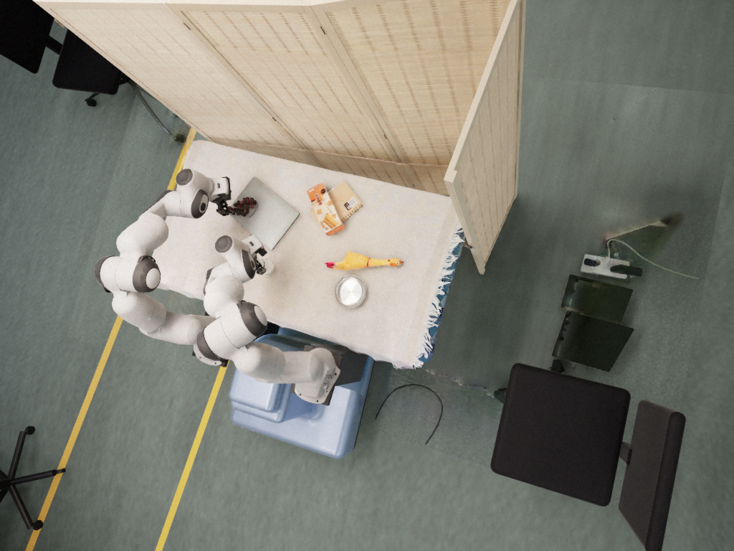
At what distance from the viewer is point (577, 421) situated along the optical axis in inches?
82.95

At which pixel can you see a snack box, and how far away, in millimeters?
[322, 207], 2158 millimeters

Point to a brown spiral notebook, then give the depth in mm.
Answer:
(348,202), 2183 mm

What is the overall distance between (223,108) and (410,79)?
0.872 m

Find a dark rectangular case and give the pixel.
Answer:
[574,341]

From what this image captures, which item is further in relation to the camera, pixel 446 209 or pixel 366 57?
pixel 446 209

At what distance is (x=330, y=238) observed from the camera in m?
2.193

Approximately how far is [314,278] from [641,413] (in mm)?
1374

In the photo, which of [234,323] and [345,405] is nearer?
[234,323]

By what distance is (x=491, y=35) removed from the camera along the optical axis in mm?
1390

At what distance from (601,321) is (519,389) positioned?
0.623 metres

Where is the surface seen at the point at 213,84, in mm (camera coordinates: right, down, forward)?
(-564, -705, 1890)

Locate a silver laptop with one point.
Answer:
(267, 224)

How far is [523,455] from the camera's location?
7.030 feet

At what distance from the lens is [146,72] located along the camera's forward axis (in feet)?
6.226

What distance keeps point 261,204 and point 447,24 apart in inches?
47.86

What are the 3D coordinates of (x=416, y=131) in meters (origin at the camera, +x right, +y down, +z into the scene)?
(0.196, -0.566, 2.017)

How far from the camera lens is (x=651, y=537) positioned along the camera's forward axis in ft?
5.077

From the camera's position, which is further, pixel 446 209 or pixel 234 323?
pixel 446 209

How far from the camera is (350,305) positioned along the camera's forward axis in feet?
6.958

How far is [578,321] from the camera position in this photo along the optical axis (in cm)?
250.0

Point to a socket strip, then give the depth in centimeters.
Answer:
[625, 270], 252.2 centimeters

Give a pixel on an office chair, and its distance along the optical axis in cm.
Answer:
[545,415], 214.2 cm
